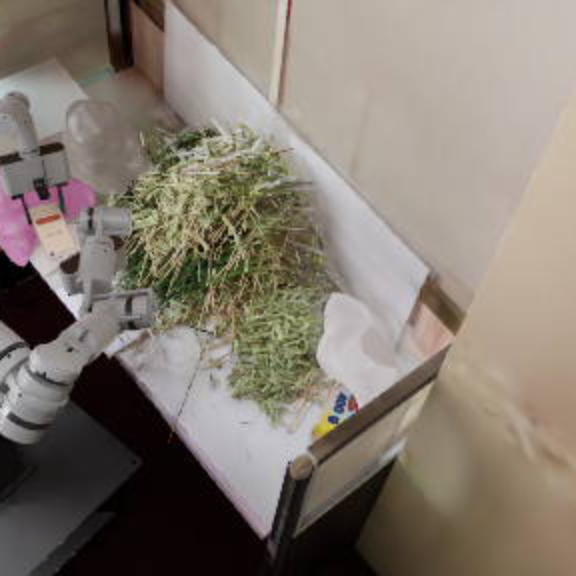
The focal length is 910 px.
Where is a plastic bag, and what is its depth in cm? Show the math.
Pixel: (357, 335)
Endpoints: (322, 369), (384, 324)
Size in the image = √((384 - 322)² + (369 - 324)²) = 77 px
Real size ≈ 19.3 cm
Depth = focal length · real size / size in the image = 910 · 19.3 / 77 = 228.1 cm
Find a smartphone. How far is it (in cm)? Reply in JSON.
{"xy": [59, 229], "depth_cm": 226.2}
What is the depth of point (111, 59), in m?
2.69
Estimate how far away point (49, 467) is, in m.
2.50
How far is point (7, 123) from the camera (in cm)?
198.6
